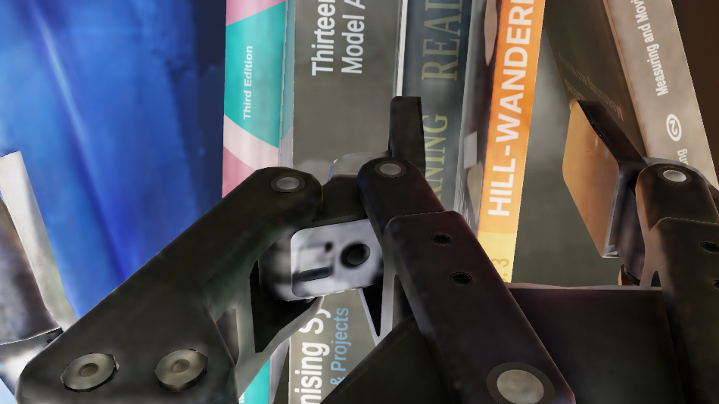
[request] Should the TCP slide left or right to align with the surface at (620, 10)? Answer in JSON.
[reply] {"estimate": "right"}
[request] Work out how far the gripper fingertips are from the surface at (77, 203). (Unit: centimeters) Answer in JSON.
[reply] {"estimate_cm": 11.8}
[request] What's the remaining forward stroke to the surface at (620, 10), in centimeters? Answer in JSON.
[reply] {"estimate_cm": 7.8}
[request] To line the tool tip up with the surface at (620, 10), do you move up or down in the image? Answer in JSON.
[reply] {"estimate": "up"}
